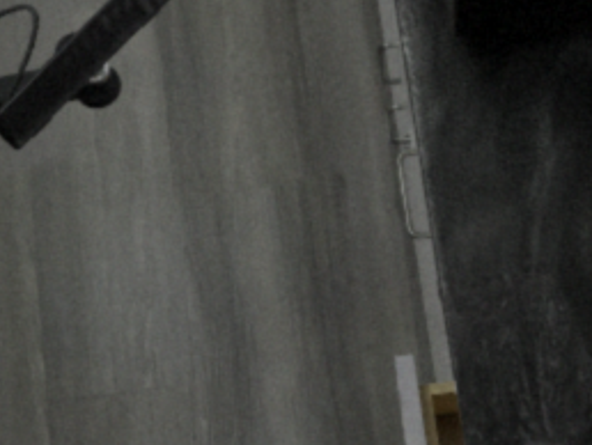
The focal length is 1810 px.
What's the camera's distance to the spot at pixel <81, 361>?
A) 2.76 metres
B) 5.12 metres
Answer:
A
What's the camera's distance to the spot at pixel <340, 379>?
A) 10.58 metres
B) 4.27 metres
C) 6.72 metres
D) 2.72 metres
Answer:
D
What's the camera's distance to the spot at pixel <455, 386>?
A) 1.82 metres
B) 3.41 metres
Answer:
A
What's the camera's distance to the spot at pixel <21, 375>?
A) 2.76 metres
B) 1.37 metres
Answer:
A
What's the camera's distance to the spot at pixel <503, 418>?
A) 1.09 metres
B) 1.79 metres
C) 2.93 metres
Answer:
B
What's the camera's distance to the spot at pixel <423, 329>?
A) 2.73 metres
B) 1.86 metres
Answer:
A
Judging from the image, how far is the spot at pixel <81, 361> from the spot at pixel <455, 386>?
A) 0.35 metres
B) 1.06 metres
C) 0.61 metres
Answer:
B
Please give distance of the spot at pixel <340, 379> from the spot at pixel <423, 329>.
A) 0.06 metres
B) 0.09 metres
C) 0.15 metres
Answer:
C
